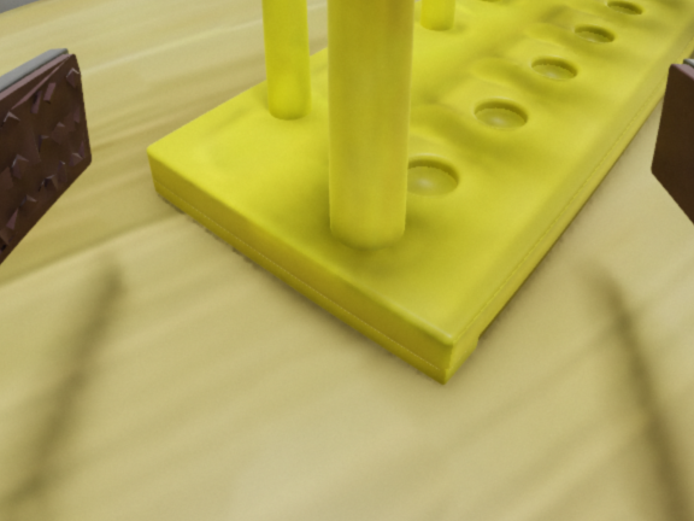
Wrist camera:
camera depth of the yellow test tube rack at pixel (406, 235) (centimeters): 11.7
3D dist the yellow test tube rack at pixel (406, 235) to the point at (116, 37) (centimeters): 15.2
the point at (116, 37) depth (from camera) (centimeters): 21.0
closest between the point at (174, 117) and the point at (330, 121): point at (330, 121)
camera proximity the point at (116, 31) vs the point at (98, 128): point at (98, 128)
